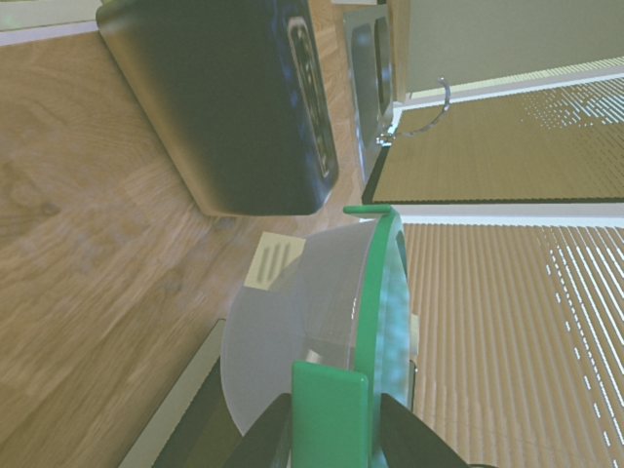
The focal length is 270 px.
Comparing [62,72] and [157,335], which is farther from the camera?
[157,335]

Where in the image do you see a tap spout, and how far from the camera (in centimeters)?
[446, 85], 112.4 centimeters

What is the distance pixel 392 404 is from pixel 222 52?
0.238 m

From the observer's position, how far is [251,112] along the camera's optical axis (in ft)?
0.731

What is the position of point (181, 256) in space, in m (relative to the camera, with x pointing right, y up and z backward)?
(-0.150, -0.026, -0.310)

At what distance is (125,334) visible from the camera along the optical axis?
10.10 inches

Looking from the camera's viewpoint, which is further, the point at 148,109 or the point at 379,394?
the point at 148,109

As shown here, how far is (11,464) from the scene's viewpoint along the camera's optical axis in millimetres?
189

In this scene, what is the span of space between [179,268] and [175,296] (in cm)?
3.2

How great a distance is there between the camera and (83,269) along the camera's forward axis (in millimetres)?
224

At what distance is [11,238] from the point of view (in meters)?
0.185

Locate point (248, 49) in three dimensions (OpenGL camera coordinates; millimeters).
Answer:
(-46, 132, -193)

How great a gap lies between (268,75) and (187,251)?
8.43 inches

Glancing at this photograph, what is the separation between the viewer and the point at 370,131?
1.213m

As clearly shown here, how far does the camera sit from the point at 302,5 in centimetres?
22.0

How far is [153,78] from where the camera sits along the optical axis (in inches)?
9.19

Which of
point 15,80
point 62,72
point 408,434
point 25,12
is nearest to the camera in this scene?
point 408,434

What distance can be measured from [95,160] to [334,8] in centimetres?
75.8

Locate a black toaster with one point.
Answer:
(222, 95)
